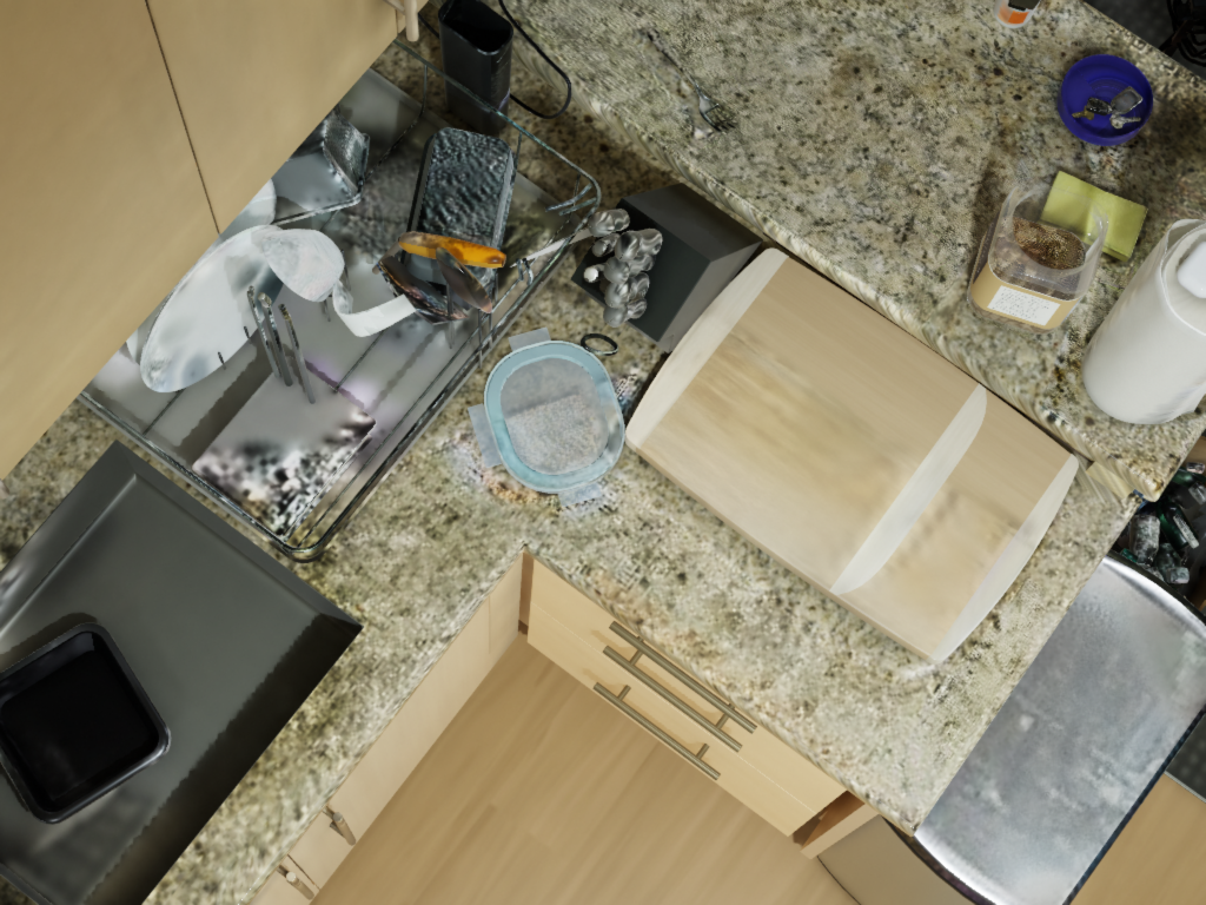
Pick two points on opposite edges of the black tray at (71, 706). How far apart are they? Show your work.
Actual size ≈ 19.4 cm
Edge pixels: (28, 655), (112, 790)
Size in the image = sqrt((112 - 28)^2 + (790 - 655)^2) = 159 px
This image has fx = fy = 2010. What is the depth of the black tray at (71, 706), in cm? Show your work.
Depth = focal length * actual size / size in the image = 2010 * 19.4 / 159 = 245.2 cm
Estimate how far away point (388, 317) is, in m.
2.273
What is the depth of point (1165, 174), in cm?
245.9
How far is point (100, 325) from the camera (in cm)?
175.9
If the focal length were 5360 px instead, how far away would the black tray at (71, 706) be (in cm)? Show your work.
Depth = focal length * actual size / size in the image = 5360 * 19.4 / 159 = 654.0 cm
